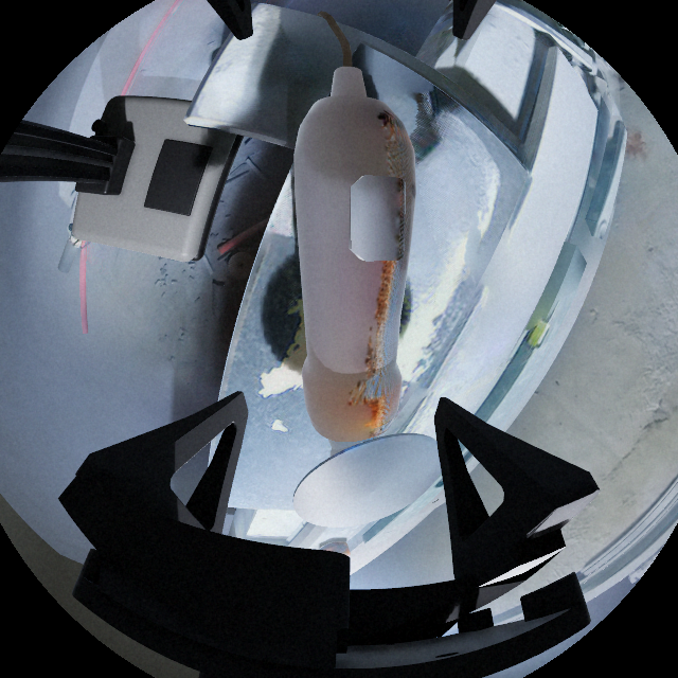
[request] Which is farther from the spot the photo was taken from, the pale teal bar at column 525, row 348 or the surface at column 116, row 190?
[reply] The more distant is the surface at column 116, row 190.
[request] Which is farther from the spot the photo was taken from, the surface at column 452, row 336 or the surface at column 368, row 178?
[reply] The more distant is the surface at column 452, row 336.
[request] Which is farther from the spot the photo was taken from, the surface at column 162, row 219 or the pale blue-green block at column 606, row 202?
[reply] The more distant is the surface at column 162, row 219.
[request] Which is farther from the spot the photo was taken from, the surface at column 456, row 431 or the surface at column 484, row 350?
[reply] The more distant is the surface at column 484, row 350.
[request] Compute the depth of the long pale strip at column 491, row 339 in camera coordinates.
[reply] Maybe 10.6 inches.
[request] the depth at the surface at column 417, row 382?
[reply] Close to 10.4 inches.
